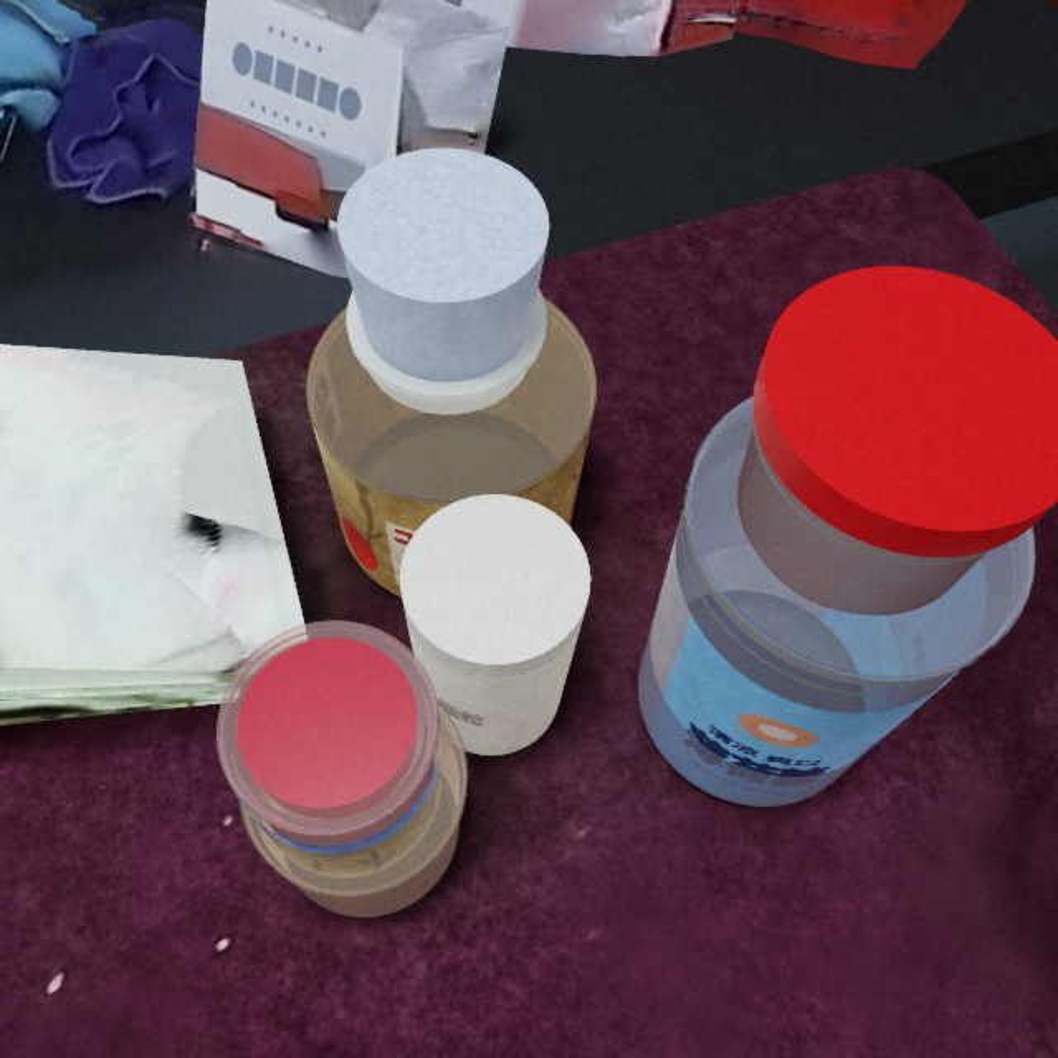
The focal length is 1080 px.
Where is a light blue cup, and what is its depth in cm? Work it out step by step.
Pixel: (481, 253)
Endpoints: (443, 148), (443, 381)
Span in pixels = 381 - 148 = 233 px
Actual span ≈ 8.5 cm
Distance = focal length × actual span / span in pixels = 1080 × 8.5 / 233 = 39.4 cm
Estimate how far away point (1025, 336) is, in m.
0.29
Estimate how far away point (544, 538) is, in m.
0.39
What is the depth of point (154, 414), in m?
0.47
